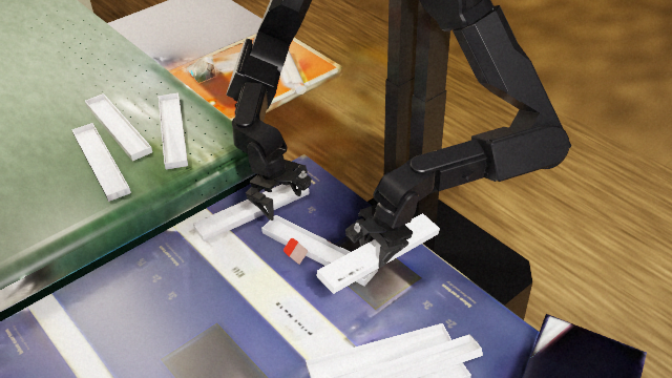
The camera depth at the red pink block at (296, 247) is 1.69 m.
From the viewpoint of this photo, point (477, 347) is 1.46 m away.
The picture puts the long white box at (345, 267) at a depth of 1.48 m.
Of point (113, 45) and point (288, 358), the one farther from the camera is point (113, 45).
Between the red pink block at (296, 247) and the long white box at (345, 267), the distance is 0.24 m.
Along the camera's viewing axis, point (452, 5) is 1.35 m out.
Depth comparison of point (80, 371) and point (228, 252): the farther is point (228, 252).
